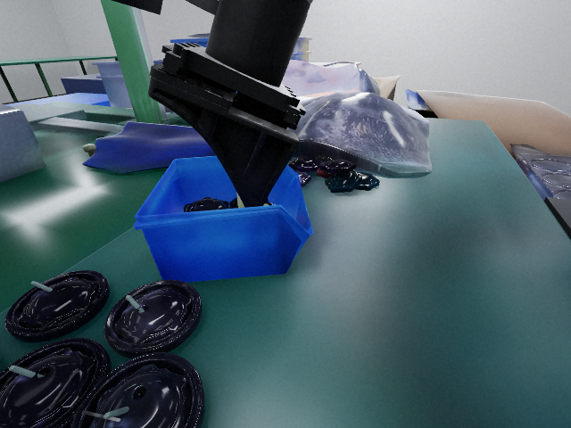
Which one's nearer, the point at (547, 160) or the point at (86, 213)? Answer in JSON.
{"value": "point at (86, 213)"}
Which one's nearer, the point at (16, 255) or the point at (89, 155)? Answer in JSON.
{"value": "point at (16, 255)"}
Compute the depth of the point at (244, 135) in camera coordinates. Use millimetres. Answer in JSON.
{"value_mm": 207}
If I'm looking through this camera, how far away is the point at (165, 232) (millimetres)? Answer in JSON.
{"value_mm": 204}
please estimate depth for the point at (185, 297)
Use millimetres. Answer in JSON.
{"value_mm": 206}
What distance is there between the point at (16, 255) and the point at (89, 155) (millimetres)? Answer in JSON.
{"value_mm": 321}
